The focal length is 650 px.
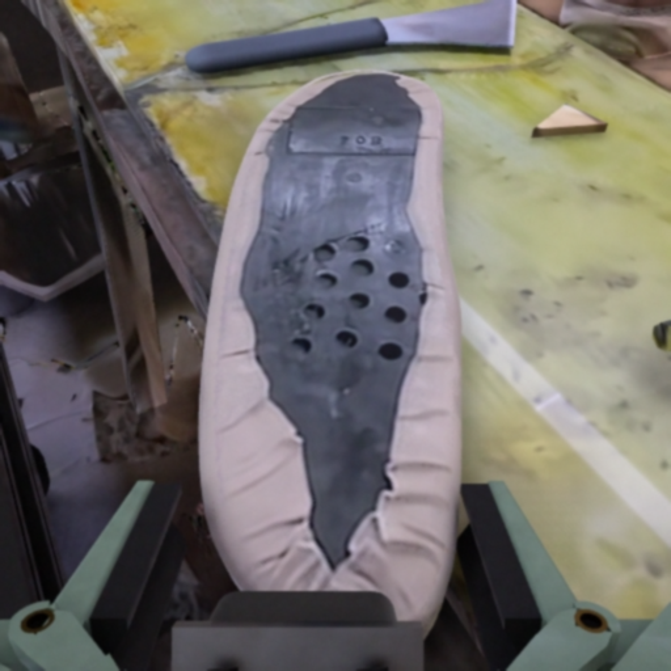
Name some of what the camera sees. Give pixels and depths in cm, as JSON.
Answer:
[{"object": "shoe insole", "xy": [279, 404], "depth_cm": 19.6}]

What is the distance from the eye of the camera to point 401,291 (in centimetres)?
22.7

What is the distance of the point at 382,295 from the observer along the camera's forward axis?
0.226 m

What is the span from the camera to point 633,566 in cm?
18.7

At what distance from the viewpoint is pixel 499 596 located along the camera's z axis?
137 millimetres

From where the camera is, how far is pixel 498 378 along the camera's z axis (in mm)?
231

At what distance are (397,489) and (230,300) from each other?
0.293 ft

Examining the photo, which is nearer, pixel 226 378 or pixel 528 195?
pixel 226 378

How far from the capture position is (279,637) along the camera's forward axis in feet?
0.228

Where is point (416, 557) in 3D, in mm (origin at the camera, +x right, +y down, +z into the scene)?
(21, 57, 165)

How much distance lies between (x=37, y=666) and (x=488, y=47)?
0.383 metres

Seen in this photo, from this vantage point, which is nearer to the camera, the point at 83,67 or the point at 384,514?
the point at 384,514

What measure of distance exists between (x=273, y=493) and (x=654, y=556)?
0.113 m

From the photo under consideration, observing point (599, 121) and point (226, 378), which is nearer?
point (226, 378)

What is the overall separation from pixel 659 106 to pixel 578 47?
0.070 metres

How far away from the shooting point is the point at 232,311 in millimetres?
221

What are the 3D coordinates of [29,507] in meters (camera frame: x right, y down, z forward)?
(-0.293, 0.165, 0.620)

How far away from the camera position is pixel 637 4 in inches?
15.06
